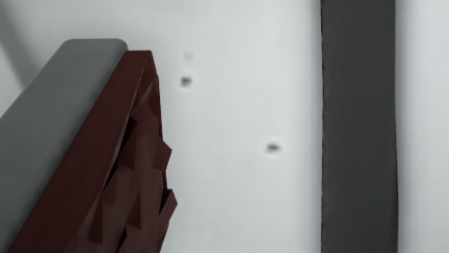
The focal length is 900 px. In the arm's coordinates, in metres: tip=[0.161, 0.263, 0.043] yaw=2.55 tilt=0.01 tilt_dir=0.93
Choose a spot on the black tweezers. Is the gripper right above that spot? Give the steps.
Black tweezers: at (371, 19)
Where the gripper would land: (350, 12)
Offset right in the picture ≈ 0.002 m
Offset up in the picture ≈ -0.001 m
Picture right, in the arm's axes = (cos(yaw), sin(yaw)) = (cos(2.55), sin(2.55)) = (-0.830, 0.558)
Picture up, in the arm's axes = (-sin(yaw), cos(yaw)) = (-0.558, -0.830)
Move = offset right * picture right + offset up * picture up = 0.002 * (-0.830, 0.558) + (-0.001) * (-0.558, -0.830) = (-0.001, 0.002) m
Goal = tip + move = (0.161, 0.263) + (-0.001, 0.002) = (0.160, 0.265) m
Length of the move = sqrt((-0.001)^2 + 0.002^2) = 0.002 m
Lined up (within 0.02 m)? 0.002 < 0.02, so yes
